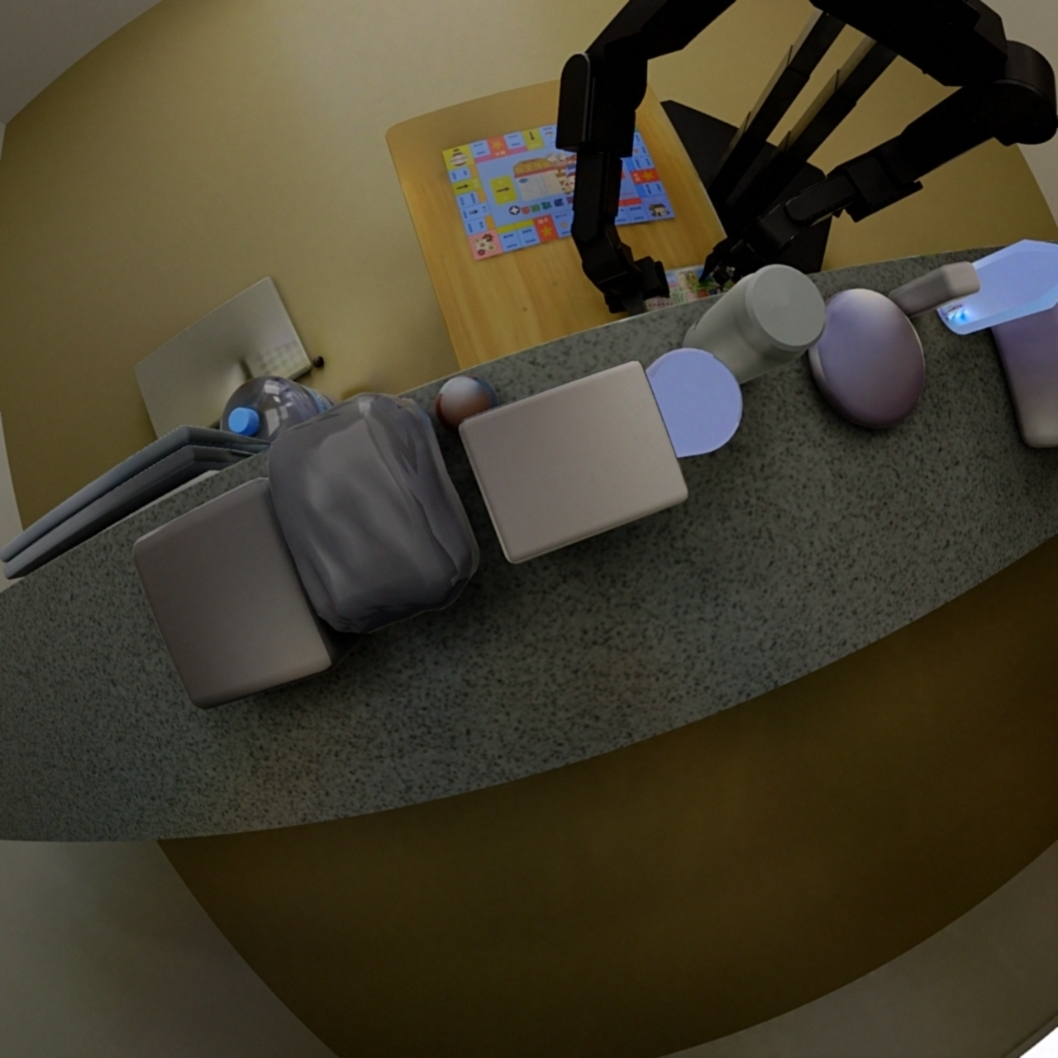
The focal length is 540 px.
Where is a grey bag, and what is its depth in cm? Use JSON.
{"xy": [369, 548], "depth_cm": 42.9}
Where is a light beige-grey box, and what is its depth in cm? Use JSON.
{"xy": [588, 436], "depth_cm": 36.9}
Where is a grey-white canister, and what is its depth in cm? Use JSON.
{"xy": [769, 307], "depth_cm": 37.5}
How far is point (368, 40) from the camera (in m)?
1.355
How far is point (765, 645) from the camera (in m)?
0.587
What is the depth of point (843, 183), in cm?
68.2
